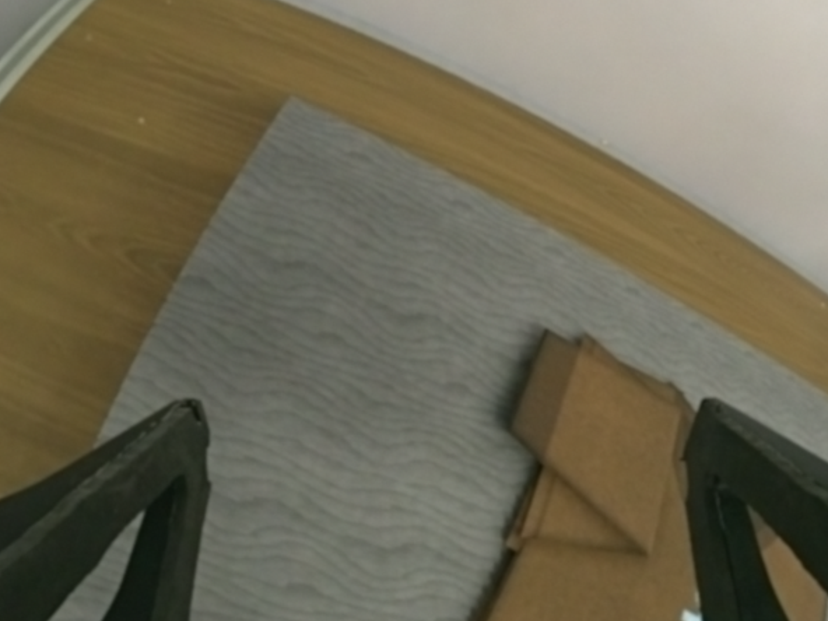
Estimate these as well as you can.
Question: Distance of the spot at 86,347 from the gripper fingertips in millimetres? Answer in JSON.
Answer: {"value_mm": 255}

Question: How big is the gap between the gripper tips and the spot at 562,311 in millimetres? Answer in JSON.
Answer: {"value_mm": 226}

Question: How far is the spot at 456,130 in front of your fingers, counting only the direction they point in millimetres? Answer in JSON.
Answer: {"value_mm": 399}

Question: Which way should I jog the tool to line it up with the spot at 456,130, left or right? Answer in JSON.
Answer: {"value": "right"}

